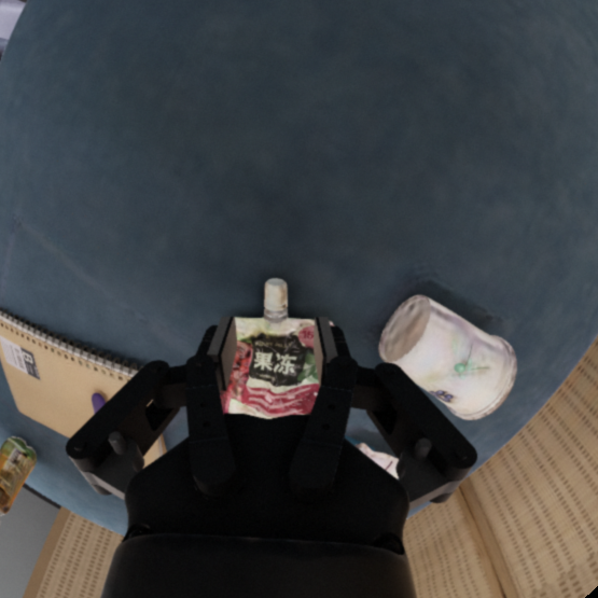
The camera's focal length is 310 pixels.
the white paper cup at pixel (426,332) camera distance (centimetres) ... 18
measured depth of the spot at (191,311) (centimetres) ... 22
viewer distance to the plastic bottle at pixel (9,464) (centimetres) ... 27
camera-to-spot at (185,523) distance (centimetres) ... 6
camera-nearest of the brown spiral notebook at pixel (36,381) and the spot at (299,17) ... spot at (299,17)
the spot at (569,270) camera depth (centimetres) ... 23
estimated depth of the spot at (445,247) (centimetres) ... 21
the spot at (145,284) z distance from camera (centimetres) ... 21
